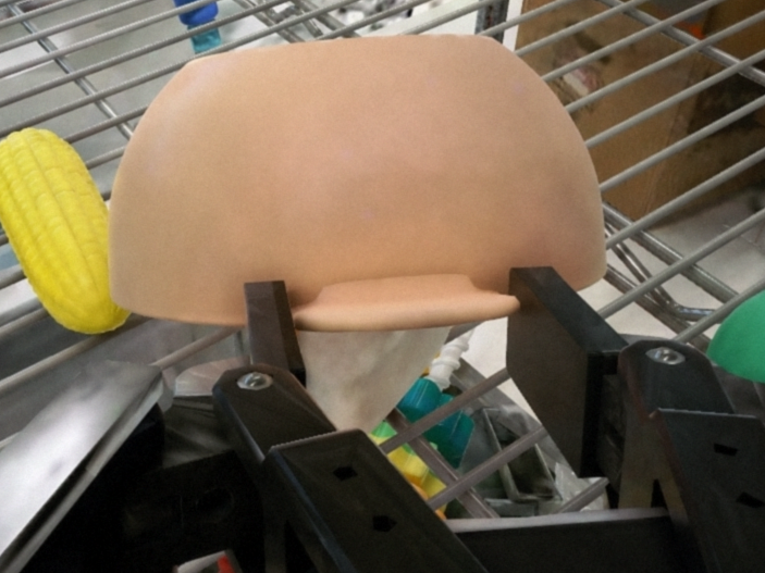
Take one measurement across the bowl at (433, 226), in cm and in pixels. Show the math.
Physical size ≈ 10.3 cm
Opposite edges: (110, 198), (595, 172)
Size in the image = √((595 − 110)² + (198 − 172)²) = 486 px
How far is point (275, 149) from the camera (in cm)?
17.2
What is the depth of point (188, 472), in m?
0.114
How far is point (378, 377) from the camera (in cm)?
23.3
